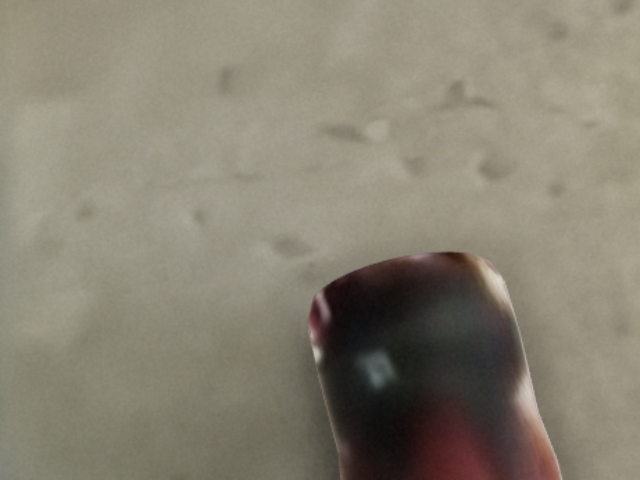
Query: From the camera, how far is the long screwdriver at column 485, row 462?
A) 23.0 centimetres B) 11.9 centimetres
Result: A) 23.0 centimetres
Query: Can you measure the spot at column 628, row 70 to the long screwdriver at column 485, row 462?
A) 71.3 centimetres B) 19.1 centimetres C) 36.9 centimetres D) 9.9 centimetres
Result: D) 9.9 centimetres
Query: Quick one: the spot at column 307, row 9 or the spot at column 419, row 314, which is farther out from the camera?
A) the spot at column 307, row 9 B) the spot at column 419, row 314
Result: A) the spot at column 307, row 9
